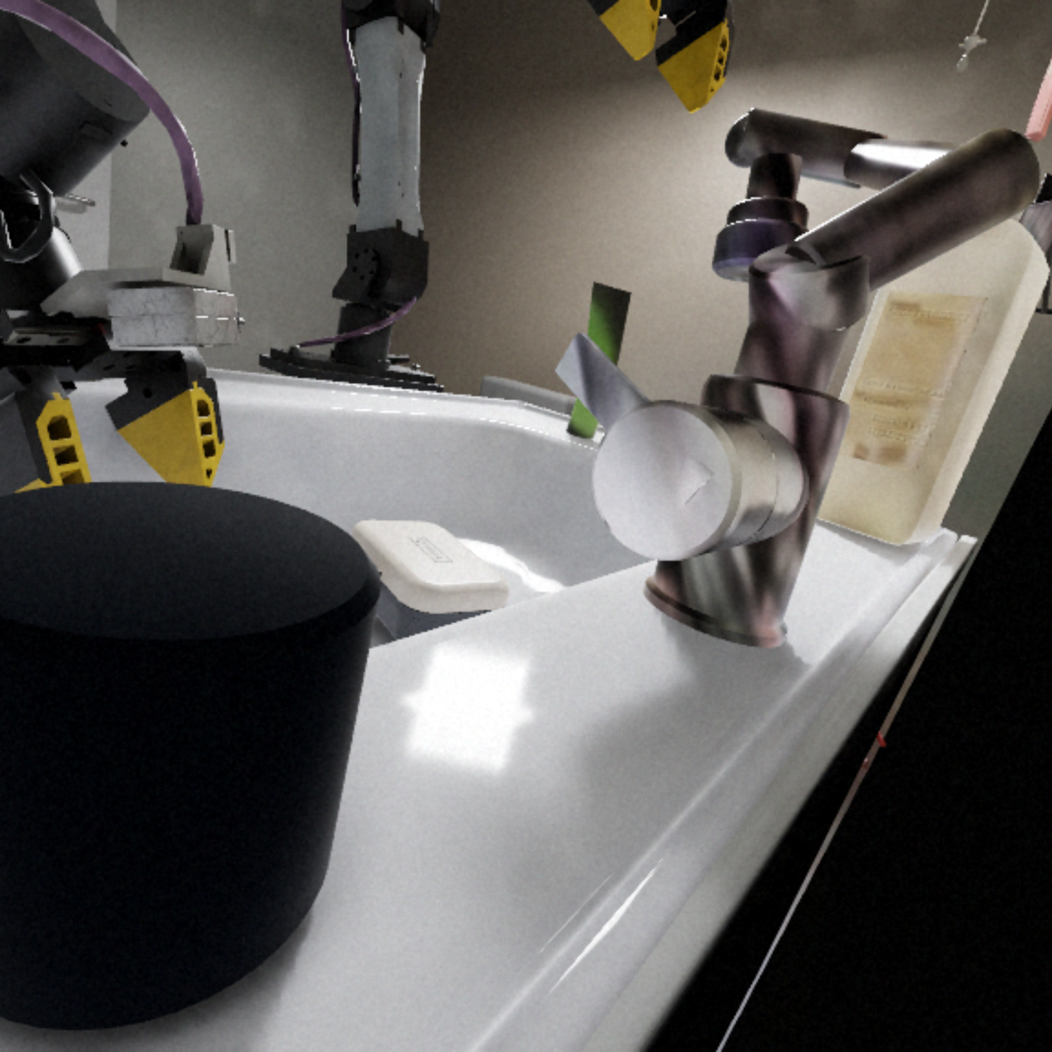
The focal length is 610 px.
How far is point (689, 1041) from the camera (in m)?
0.545
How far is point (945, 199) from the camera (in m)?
0.185
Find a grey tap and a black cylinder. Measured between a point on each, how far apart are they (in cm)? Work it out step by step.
Grey tap: pixel (707, 464), depth ≈ 16.5 cm
Black cylinder: pixel (119, 660), depth ≈ 5.3 cm
Difference in the image plane ≈ 10.2 cm
Depth difference = 16.5 - 5.3 = 11.2 cm
Total distance = sqrt(difference in the image plane^2 + depth difference^2) = sqrt(10.2^2 + 11.2^2) = 15.1 cm
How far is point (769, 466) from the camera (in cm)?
17.9
